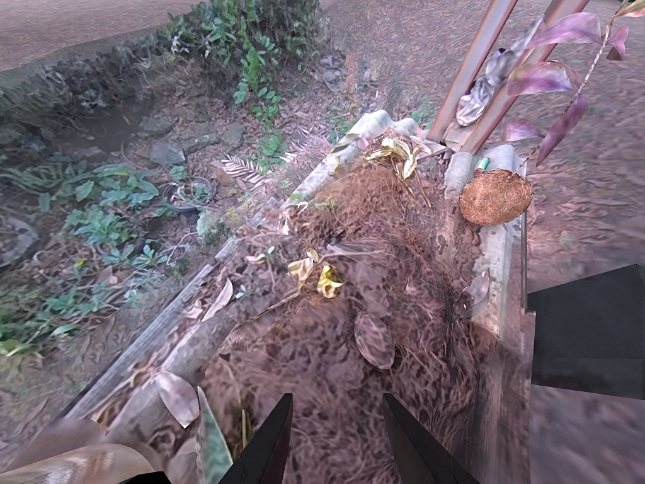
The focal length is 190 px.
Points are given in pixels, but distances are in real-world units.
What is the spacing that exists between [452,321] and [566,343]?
0.298 meters

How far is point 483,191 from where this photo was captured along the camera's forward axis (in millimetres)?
272

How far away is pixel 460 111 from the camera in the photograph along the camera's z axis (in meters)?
0.358

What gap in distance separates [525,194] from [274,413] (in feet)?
1.216

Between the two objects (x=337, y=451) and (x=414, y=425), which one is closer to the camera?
(x=414, y=425)

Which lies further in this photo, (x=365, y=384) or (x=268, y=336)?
(x=268, y=336)

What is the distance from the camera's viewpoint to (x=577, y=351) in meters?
0.315

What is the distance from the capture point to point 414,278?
0.211 metres

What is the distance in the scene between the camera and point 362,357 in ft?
0.541

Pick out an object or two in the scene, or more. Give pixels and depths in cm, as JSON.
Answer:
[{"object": "brown coir ball", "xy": [489, 197], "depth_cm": 26.7}, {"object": "crumpled yellow leaf", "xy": [329, 278], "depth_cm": 22.6}, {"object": "broad snake plant leaf", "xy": [217, 461], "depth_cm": 15.8}]

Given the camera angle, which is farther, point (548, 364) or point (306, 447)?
point (548, 364)

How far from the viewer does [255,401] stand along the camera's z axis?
7.19 inches

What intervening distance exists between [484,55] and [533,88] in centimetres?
18.0

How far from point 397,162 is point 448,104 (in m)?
0.149

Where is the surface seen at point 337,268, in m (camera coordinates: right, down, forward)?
(0.018, 0.033, 0.235)

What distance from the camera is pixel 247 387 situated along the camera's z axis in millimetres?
194

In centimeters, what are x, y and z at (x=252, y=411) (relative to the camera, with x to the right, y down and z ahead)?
(-6.5, 15.7, 17.7)

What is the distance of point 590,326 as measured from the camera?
0.313 m
